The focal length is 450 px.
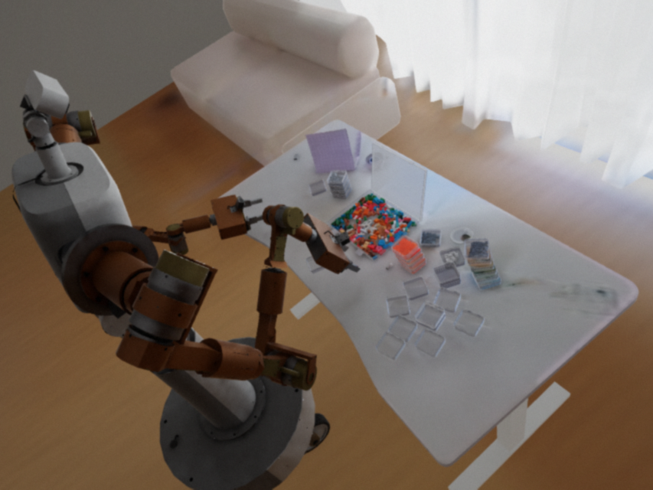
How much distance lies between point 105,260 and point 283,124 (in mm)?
1931

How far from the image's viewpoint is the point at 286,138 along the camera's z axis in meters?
2.54

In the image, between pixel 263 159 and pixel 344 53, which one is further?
pixel 263 159

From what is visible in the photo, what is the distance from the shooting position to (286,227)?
0.98 metres

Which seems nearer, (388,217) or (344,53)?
(388,217)

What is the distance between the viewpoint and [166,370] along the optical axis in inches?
48.50

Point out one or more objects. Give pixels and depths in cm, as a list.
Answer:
- empty clear box (390, 344): 109.9 cm
- purple baseplate (326, 155): 158.4 cm

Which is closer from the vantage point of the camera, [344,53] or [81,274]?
[81,274]

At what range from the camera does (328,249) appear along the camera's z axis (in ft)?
3.53

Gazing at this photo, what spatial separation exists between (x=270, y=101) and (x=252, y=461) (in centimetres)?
205.2

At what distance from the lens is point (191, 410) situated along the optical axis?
62.96 inches

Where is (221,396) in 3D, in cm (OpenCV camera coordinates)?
(-32.4, 46.8, 138.2)

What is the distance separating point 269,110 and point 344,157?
1282 millimetres

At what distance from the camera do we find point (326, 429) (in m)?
1.70

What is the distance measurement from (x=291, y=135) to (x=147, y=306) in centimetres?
205.3

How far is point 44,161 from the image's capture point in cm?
83.1

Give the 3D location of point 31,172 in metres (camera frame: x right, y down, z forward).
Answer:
(-0.589, -0.145, 0.877)

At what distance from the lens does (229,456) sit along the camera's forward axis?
1.45m
